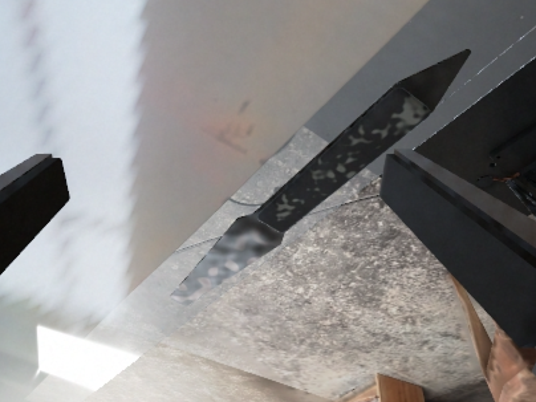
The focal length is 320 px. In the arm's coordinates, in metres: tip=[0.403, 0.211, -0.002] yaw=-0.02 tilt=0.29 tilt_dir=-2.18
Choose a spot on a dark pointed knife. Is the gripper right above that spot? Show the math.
Dark pointed knife: pixel (401, 114)
Spot straight below the gripper: (245, 92)
Gap right in the image ≈ 0.057 m
Gap up in the image ≈ -0.002 m
Image right, in the arm's axes = (cos(yaw), sin(yaw)) = (cos(-0.02), sin(-0.02)) = (1.000, -0.020)
Image up, in the arm's axes = (-sin(yaw), cos(yaw)) = (0.020, 1.000)
Move = gap right × image right + gap up × image up = 0.057 × (1.000, -0.020) + (-0.002) × (0.020, 1.000) = (0.057, -0.003) m
New position = tip + move = (0.403, 0.211) + (0.057, -0.003) = (0.460, 0.208) m
Length of the move = √(0.057² + (-0.003)²) = 0.057 m
Lined up (within 0.02 m)? 0.057 ≥ 0.02, so no
